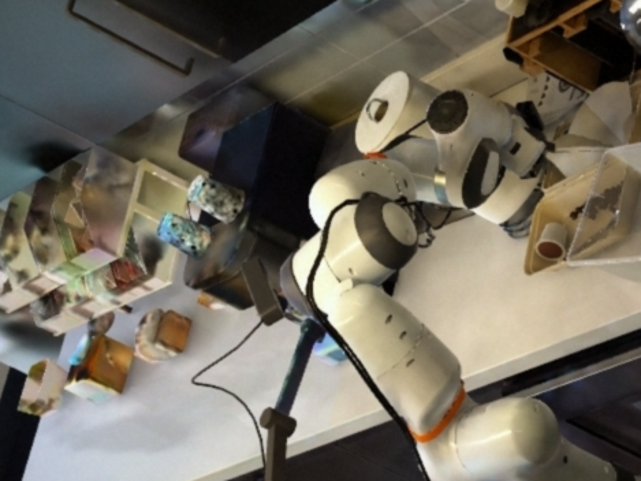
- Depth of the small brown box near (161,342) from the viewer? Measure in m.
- 5.51 metres.
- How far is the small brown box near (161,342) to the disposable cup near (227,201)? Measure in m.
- 0.82 metres.
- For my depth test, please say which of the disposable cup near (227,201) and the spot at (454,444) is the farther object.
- The disposable cup near (227,201).
